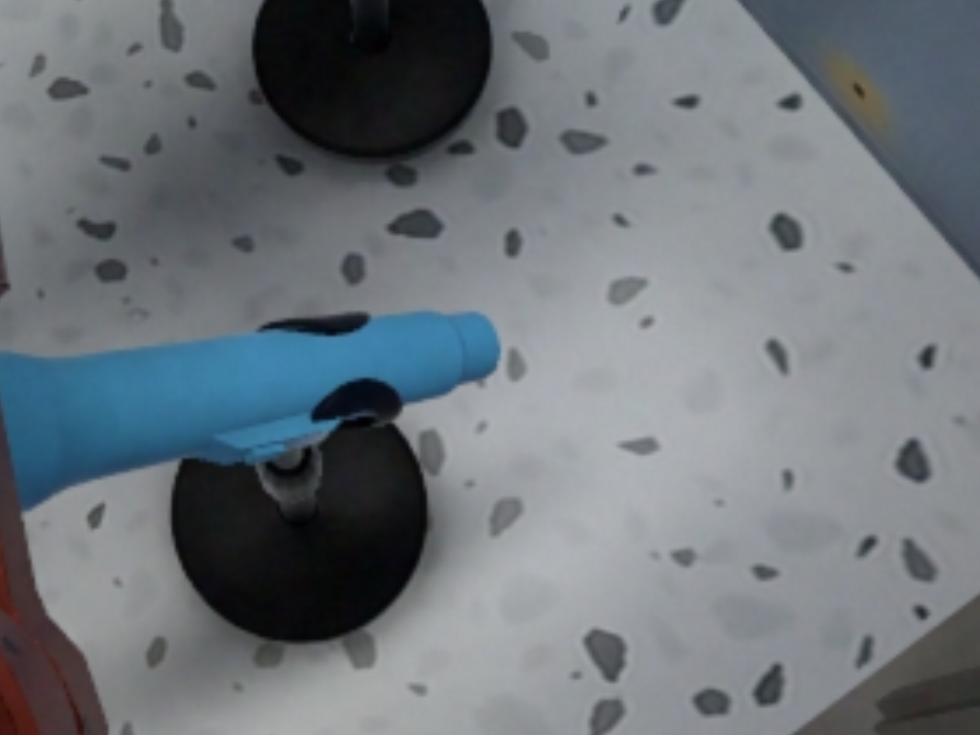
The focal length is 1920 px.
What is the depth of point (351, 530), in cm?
82.6
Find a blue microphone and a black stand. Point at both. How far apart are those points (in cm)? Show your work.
Blue microphone: pixel (281, 376), depth ≈ 57.6 cm
Black stand: pixel (383, 29), depth ≈ 87.1 cm
Difference across the image ≈ 12.6 cm
Depth difference = 87.1 − 57.6 = 29.5 cm
Total distance = √(difference across the image² + depth difference²) = √(12.6² + 29.5²) = 32.1 cm
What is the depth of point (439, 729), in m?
0.814
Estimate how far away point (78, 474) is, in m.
0.534
